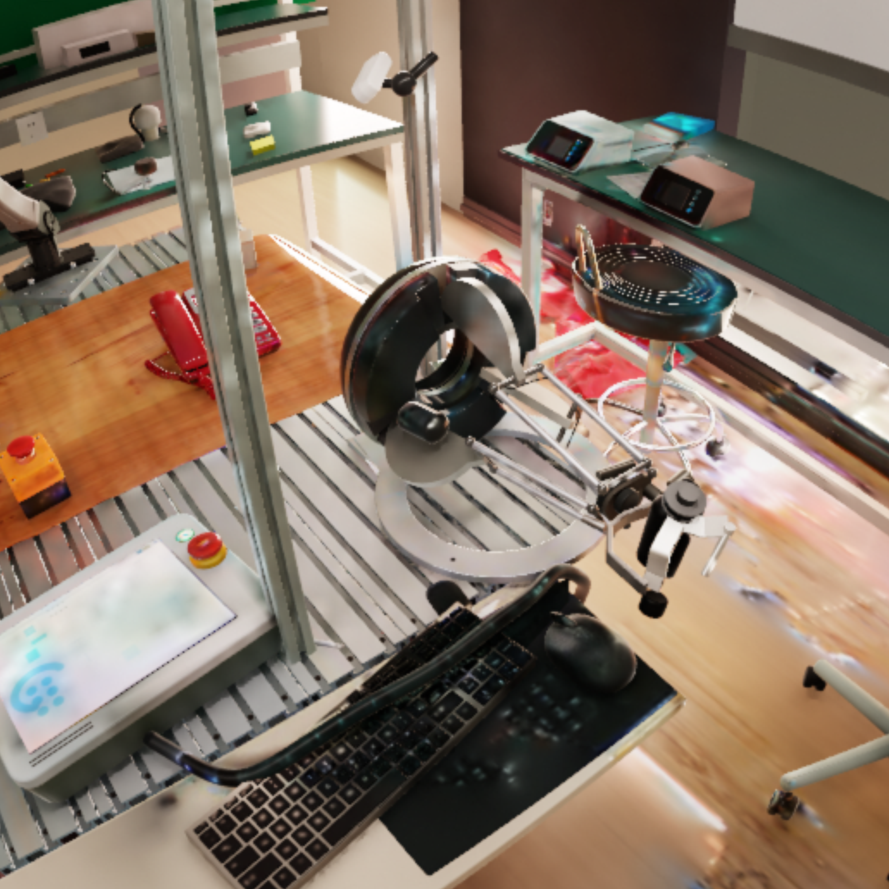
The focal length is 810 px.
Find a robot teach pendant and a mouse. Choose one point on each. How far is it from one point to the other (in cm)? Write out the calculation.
Robot teach pendant: at (45, 657), depth: about 72.2 cm
Mouse: at (596, 669), depth: about 74.5 cm
Difference in the image plane: about 55.2 cm
Depth difference = 74.5 - 72.2 = 2.3 cm
Straight-line distance = sqrt(difference in the image plane^2 + depth difference^2) = sqrt(55.2^2 + 2.3^2) = 55.2 cm
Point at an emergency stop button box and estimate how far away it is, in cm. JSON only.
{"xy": [38, 483], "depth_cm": 92.9}
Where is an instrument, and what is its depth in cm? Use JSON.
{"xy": [596, 150], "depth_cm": 178.8}
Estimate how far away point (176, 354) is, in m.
1.14
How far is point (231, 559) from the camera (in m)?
0.83
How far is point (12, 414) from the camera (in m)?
1.12
